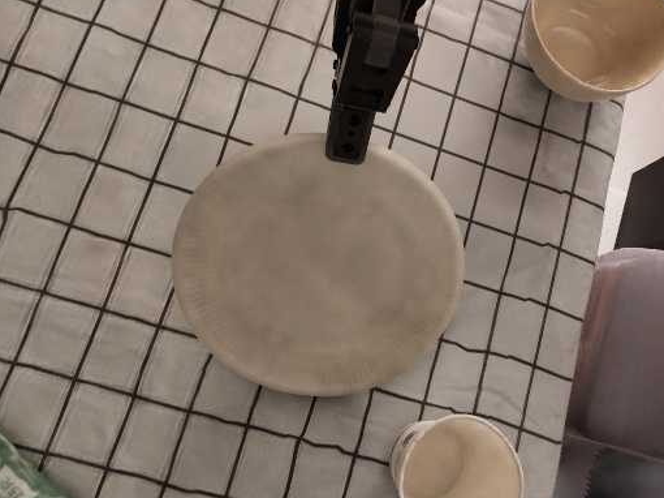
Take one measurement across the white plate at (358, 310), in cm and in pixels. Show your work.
True size ≈ 17.7 cm
Edge pixels: (173, 237), (460, 291)
Apparent size = sqrt((460 - 173)^2 + (291 - 237)^2) = 292 px
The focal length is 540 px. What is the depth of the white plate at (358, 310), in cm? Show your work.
Depth = focal length * true size / apparent size = 540 * 17.7 / 292 = 32.7 cm
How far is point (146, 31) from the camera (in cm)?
39.3
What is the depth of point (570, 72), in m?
0.449
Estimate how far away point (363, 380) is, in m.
0.372
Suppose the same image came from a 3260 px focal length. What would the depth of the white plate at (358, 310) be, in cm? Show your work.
Depth = focal length * true size / apparent size = 3260 * 17.7 / 292 = 197.6 cm
